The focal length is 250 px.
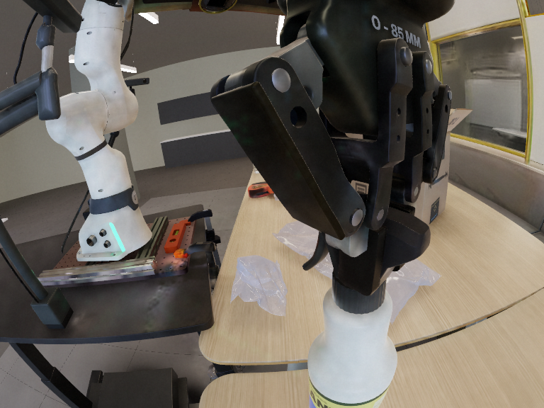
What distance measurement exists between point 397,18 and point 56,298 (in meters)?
0.61

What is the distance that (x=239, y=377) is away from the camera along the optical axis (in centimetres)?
30.7

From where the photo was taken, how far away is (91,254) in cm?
50.8

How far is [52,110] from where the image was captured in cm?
20.4

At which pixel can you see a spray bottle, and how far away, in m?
(357,362), 0.128 m

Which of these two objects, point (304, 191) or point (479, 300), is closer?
point (304, 191)

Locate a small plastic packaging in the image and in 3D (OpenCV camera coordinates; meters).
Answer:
(263, 282), at (-0.014, 0.135, 0.420)

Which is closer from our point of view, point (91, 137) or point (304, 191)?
point (304, 191)

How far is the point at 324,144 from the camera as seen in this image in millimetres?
62

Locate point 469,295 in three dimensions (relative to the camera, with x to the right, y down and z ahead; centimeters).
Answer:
(38.6, 17.9, 36.5)

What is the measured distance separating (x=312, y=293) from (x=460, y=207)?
25.40 inches

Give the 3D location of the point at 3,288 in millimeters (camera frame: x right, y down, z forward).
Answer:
(-851, 268, 439)

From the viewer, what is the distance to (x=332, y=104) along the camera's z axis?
7.8 cm

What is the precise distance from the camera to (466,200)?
2.445 feet

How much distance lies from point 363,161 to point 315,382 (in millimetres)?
151

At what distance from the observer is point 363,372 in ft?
0.42

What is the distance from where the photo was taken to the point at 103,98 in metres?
0.43

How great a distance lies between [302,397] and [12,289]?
0.85m

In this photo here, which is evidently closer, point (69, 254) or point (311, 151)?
point (311, 151)
